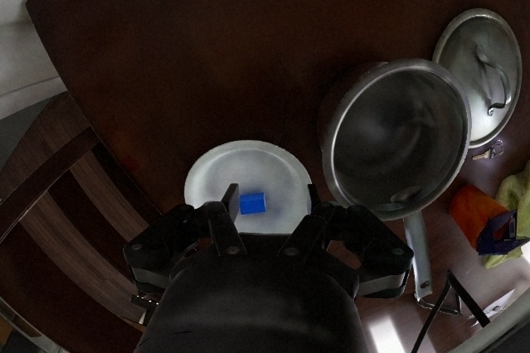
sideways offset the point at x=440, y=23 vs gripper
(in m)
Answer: right by 0.188
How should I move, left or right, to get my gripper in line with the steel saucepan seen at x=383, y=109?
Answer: right
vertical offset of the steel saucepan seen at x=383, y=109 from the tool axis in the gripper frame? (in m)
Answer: up by 0.060
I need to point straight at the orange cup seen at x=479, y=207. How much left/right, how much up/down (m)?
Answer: right by 0.280 / down by 0.066
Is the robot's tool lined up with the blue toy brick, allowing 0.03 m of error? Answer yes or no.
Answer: No
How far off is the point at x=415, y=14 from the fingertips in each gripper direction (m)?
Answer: right by 0.152 / up by 0.170 / forward by 0.076
